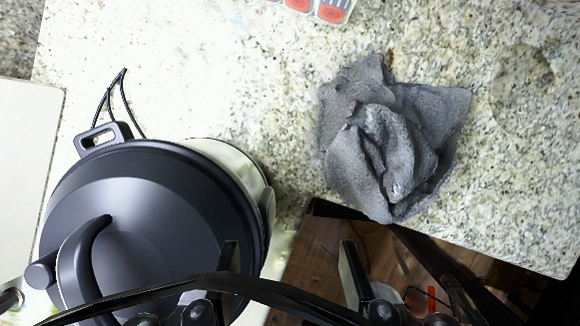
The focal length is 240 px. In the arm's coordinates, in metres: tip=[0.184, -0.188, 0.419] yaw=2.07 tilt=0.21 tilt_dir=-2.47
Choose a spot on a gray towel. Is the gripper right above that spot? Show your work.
Gray towel: pixel (399, 171)
Spot straight below the gripper: (293, 157)
Error right in the picture ≈ 0.168 m
Error up in the picture ≈ -0.006 m
Picture right, in the arm's axes = (cos(yaw), sin(yaw)) = (cos(2.07), sin(2.07)) = (-0.479, 0.878)
Picture up, in the arm's axes = (-sin(yaw), cos(yaw)) = (-0.878, -0.479)
Move = error right * picture right + error up * picture up = 0.168 * (-0.479, 0.878) + (-0.006) * (-0.878, -0.479) = (-0.075, 0.150) m
Goal = tip + move = (0.184, -0.188) + (-0.075, 0.150) = (0.109, -0.038) m
Distance to move = sqrt((-0.075)^2 + 0.150^2) = 0.168 m
Lined up (within 0.02 m)? 0.168 >= 0.02, so no
